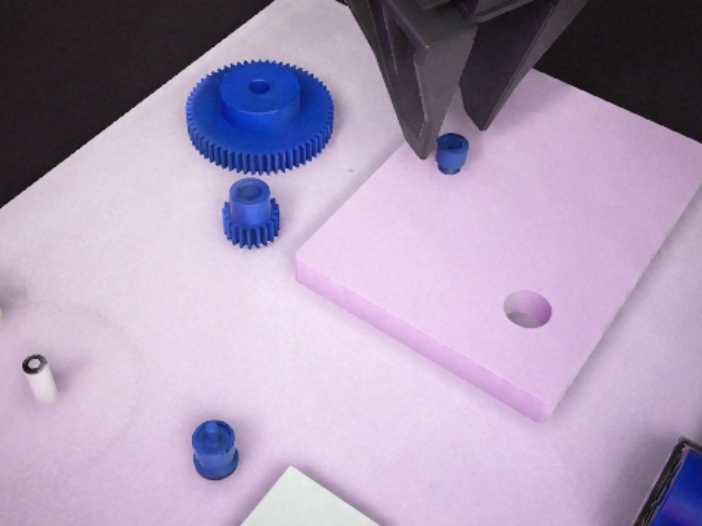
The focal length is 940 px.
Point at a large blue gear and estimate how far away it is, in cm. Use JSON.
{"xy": [226, 113], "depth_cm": 38.6}
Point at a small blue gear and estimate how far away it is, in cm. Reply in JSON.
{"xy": [247, 214], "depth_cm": 34.9}
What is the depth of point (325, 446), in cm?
30.7
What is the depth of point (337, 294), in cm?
33.9
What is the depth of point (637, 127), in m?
0.392
